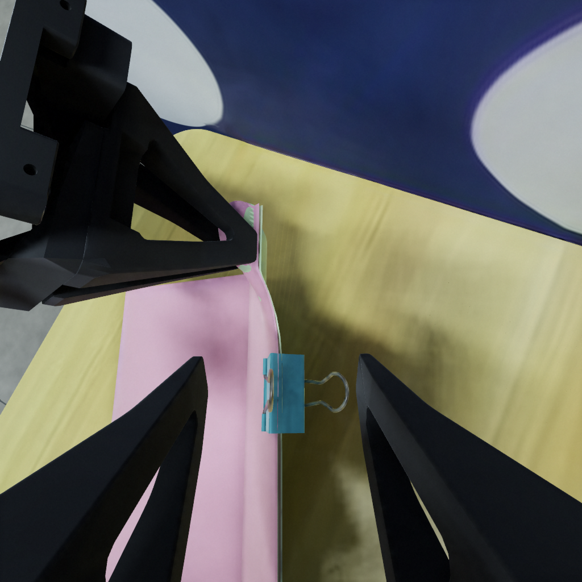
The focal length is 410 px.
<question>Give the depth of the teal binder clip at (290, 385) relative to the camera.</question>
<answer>About 0.173 meters.</answer>
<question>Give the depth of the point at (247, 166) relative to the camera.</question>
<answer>About 0.336 meters.</answer>
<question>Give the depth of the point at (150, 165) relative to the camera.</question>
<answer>About 0.151 meters.</answer>
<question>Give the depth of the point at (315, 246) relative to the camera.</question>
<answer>About 0.305 meters.</answer>
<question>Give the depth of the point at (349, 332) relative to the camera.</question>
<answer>About 0.282 meters.</answer>
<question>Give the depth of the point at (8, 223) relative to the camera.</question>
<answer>About 1.352 meters.</answer>
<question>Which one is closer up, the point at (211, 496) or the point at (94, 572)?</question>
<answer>The point at (94, 572).</answer>
